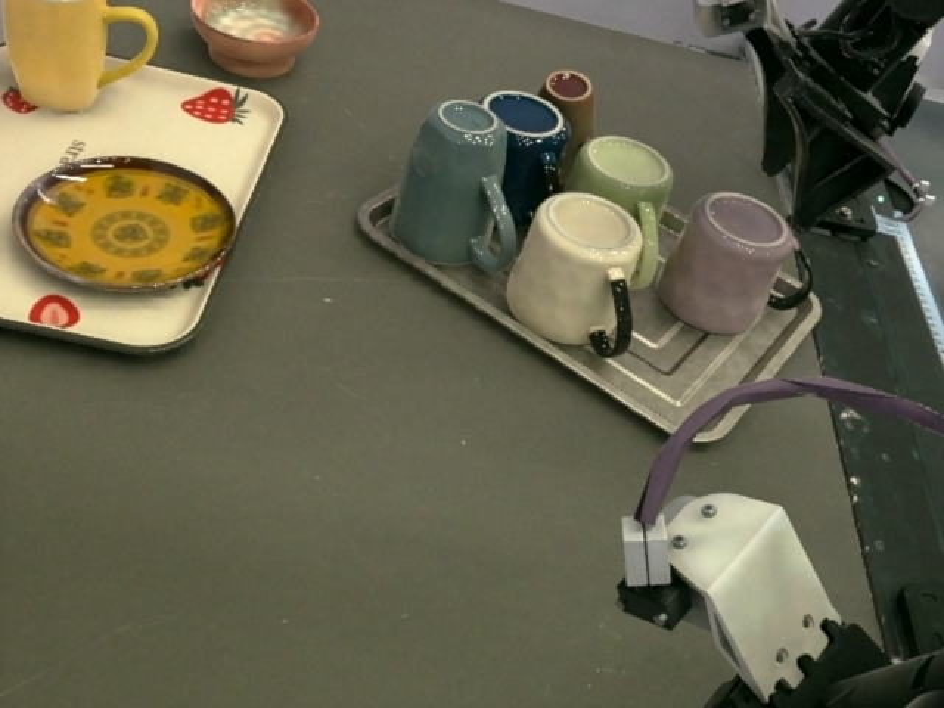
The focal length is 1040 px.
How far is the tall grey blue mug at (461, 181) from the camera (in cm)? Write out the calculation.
Physical size: about 12.8 cm
Edges: (447, 265), (476, 103)
Size in the image = sqrt((476 - 447)^2 + (265 - 103)^2) = 165 px
Distance from the camera = focal length * physical size / size in the image = 1040 * 12.8 / 165 = 80.7 cm
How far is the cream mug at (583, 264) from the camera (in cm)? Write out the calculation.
Physical size: about 11.7 cm
Edges: (559, 345), (604, 199)
Size in the image = sqrt((604 - 559)^2 + (345 - 199)^2) = 153 px
Distance from the camera = focal length * physical size / size in the image = 1040 * 11.7 / 153 = 79.5 cm
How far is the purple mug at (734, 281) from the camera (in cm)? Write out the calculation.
Physical size: about 11.2 cm
Edges: (707, 333), (773, 209)
Size in the image = sqrt((773 - 707)^2 + (333 - 209)^2) = 140 px
Distance from the camera = focal length * physical size / size in the image = 1040 * 11.2 / 140 = 83.2 cm
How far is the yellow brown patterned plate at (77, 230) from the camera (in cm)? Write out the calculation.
Physical size: about 15.5 cm
Edges: (11, 223), (235, 223)
Size in the image = 235 - 11 = 224 px
Distance from the camera = focal length * physical size / size in the image = 1040 * 15.5 / 224 = 72.0 cm
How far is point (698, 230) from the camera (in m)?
0.81
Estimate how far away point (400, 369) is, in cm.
74.4
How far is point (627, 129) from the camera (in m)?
1.06
